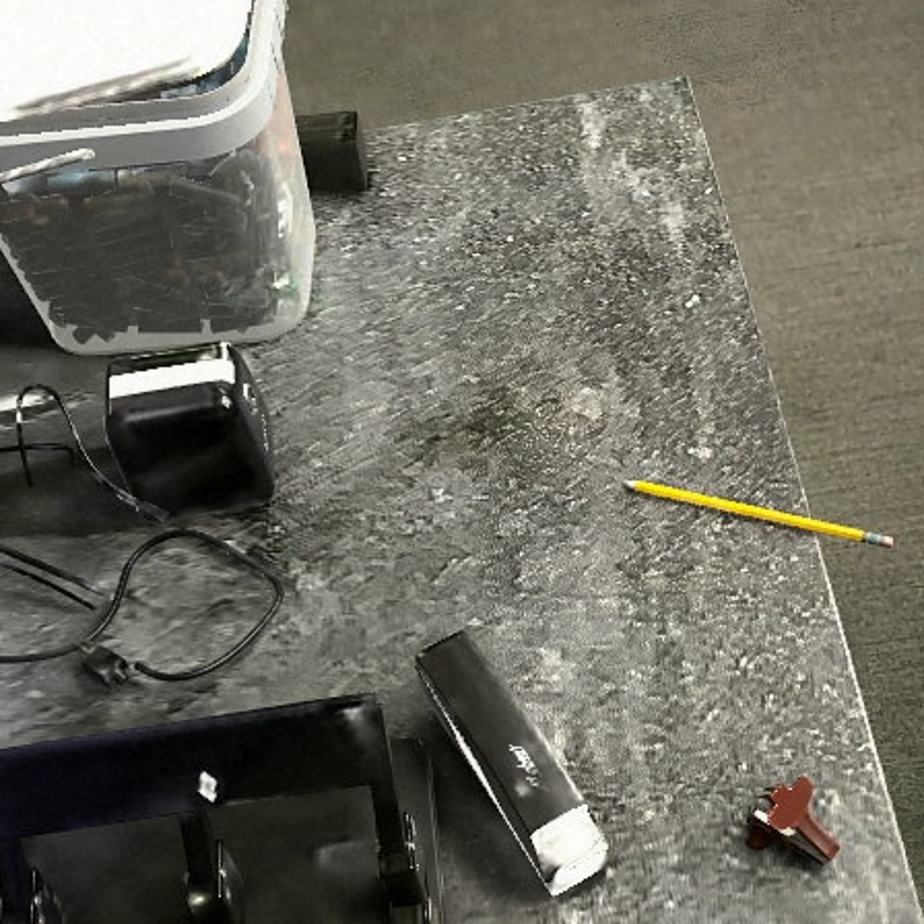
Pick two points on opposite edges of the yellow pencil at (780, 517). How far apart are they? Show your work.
Physical size ≈ 18.7 cm
Edge pixels: (621, 482), (892, 543)
Size in pixels = √((892 - 621)² + (543 - 482)²) = 278 px
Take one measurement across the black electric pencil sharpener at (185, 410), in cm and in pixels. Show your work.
Physical size ≈ 11.7 cm
Edge pixels: (175, 348), (202, 513)
Size in pixels = √((202 - 175)² + (513 - 348)²) = 167 px
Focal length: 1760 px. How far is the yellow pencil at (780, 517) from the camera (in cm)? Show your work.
Distance = focal length × physical size / size in pixels = 1760 × 18.7 / 278 = 118.4 cm
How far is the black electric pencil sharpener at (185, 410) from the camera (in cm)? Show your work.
Distance = focal length × physical size / size in pixels = 1760 × 11.7 / 167 = 123.3 cm
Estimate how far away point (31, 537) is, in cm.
126.1
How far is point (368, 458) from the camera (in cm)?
126.1
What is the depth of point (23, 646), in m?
1.206
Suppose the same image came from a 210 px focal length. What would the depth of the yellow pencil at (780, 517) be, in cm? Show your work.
Distance = focal length × physical size / size in pixels = 210 × 18.7 / 278 = 14.1 cm
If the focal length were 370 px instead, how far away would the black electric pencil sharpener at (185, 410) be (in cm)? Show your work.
Distance = focal length × physical size / size in pixels = 370 × 11.7 / 167 = 25.9 cm
